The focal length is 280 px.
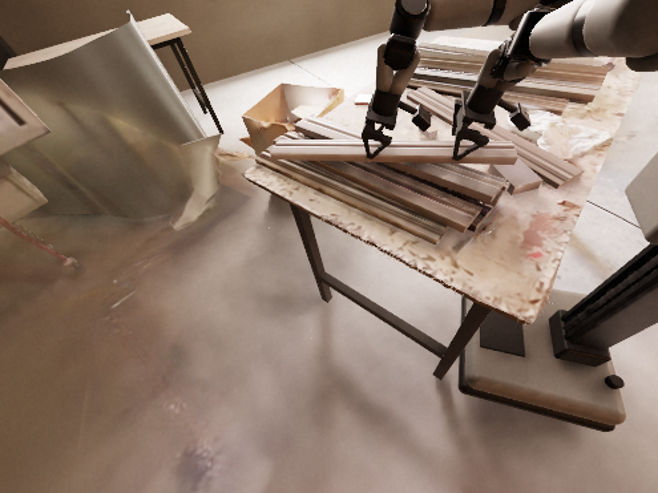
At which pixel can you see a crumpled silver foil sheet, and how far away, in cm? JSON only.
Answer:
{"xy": [557, 132], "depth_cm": 74.0}

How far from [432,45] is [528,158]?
0.704 meters

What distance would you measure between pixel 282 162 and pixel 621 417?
1308mm

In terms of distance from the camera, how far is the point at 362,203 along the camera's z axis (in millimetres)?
675

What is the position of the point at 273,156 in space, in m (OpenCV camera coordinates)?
(-0.144, -0.242, 0.755)

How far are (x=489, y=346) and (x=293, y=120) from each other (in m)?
1.813

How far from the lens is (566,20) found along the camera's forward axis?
30.5 cm

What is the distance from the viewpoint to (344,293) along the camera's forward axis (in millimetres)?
1183

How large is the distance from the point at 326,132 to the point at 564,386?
3.710ft

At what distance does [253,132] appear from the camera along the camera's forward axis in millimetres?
1653

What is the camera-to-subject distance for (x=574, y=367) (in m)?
0.934

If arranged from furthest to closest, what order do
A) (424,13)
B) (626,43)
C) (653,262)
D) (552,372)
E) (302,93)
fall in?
(302,93) → (552,372) → (653,262) → (424,13) → (626,43)

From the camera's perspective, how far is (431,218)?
0.607 meters

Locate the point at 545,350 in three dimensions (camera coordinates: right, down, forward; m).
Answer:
(0.789, 0.373, 0.981)

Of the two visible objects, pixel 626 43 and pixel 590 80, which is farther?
pixel 590 80

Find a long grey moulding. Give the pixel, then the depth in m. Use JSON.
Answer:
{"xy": [568, 95], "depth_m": 0.807}

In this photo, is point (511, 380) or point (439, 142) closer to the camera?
point (439, 142)

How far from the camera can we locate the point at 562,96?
81.6 centimetres

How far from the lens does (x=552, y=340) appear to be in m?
0.988
